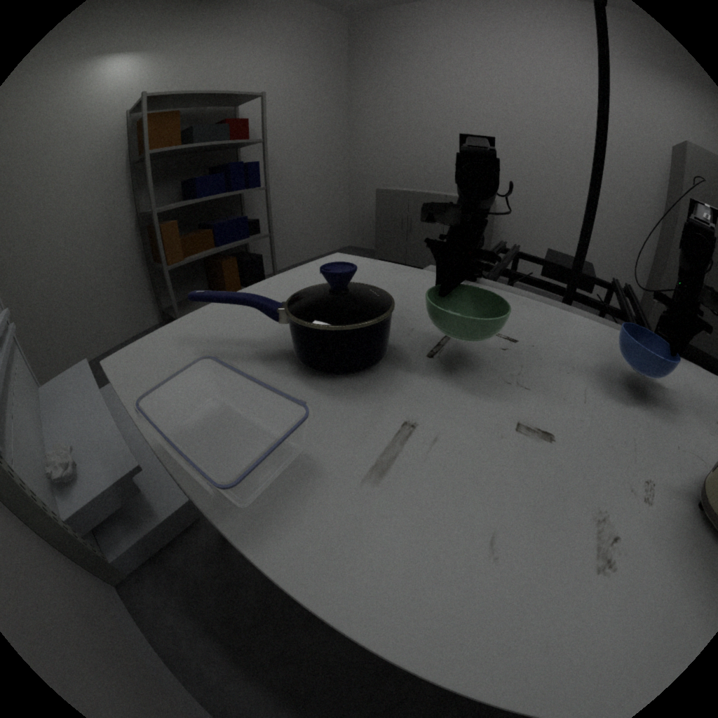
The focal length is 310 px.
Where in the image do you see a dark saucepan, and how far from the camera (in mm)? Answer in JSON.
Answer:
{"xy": [327, 346], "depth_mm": 420}

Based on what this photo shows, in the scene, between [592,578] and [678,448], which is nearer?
[592,578]

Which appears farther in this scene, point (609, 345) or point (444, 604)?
point (609, 345)

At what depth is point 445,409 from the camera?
396 millimetres

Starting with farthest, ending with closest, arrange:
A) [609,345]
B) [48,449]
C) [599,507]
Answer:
[48,449] > [609,345] > [599,507]

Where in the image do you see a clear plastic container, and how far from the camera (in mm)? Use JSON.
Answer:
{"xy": [200, 411], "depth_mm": 299}

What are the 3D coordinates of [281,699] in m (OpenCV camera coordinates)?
(-0.213, 0.934, 0.459)

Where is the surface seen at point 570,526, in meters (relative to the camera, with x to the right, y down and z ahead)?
(0.220, 0.175, 0.238)

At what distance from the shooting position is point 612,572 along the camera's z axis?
18.2 centimetres

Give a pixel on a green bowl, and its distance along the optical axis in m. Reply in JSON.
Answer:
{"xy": [469, 307], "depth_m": 0.504}

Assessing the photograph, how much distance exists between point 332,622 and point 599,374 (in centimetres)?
56.3

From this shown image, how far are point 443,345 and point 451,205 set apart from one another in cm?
23.8

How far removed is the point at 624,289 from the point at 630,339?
1116mm

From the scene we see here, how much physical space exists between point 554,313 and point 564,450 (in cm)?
45.5

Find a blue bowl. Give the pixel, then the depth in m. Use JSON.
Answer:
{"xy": [657, 350], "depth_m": 0.397}

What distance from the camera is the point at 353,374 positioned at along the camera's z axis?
46.0 centimetres

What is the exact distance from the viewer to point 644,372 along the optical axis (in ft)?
1.185

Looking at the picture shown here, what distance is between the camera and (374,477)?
0.311 meters

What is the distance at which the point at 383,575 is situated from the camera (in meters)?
0.222

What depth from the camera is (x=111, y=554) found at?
65.4 centimetres

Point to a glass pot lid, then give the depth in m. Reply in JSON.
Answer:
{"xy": [347, 310], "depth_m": 0.421}

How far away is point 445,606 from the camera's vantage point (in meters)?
0.193
